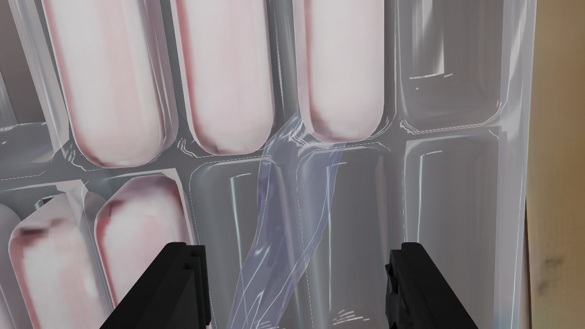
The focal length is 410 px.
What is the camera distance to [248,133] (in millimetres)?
143

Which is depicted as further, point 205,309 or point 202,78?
point 202,78

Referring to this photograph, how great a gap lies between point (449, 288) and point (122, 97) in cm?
11.9

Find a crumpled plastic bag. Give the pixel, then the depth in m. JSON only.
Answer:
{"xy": [253, 326], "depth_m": 0.172}

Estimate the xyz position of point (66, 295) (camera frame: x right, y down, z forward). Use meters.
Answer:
(-0.087, 0.050, 0.161)

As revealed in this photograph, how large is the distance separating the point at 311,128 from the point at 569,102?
119mm

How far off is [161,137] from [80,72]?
0.033 meters

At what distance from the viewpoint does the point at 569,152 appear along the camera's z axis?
182mm

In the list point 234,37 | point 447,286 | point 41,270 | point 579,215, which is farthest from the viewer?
point 579,215

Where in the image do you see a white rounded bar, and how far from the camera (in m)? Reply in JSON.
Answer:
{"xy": [211, 57], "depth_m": 0.135}

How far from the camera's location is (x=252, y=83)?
0.138 metres

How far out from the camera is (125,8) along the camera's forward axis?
13.3cm

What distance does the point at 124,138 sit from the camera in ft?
0.466

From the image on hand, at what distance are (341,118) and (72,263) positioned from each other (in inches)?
4.53

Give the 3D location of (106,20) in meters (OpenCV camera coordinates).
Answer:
(-0.059, -0.045, 0.131)

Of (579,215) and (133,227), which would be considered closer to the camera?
(133,227)

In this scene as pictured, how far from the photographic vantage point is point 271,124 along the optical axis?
0.491 ft

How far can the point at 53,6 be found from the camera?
131 millimetres

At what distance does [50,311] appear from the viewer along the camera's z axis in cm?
16.2
